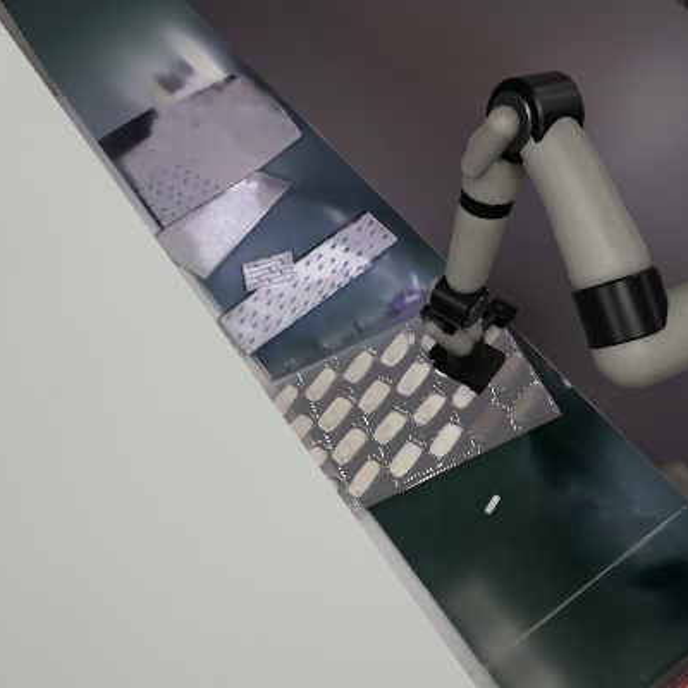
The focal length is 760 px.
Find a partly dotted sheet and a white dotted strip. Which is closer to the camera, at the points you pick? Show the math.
Partly dotted sheet: at (153, 140), depth: about 170.8 cm
White dotted strip: at (331, 276), depth: about 143.7 cm
Depths: 143.7 < 170.8
Answer: white dotted strip
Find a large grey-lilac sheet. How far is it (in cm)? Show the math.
Position in the image: (238, 147)
Edges: (191, 152), (268, 94)
Apparent size = sqrt((268 - 191)^2 + (152 - 94)^2) = 96 px
Real size: about 22.2 cm
Distance = focal length * real size / apparent size = 760 * 22.2 / 96 = 175.8 cm
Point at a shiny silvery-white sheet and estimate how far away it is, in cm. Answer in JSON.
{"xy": [210, 238], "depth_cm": 153.5}
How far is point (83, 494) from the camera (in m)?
0.757
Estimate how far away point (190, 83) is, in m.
1.786
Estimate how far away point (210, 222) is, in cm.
155.6
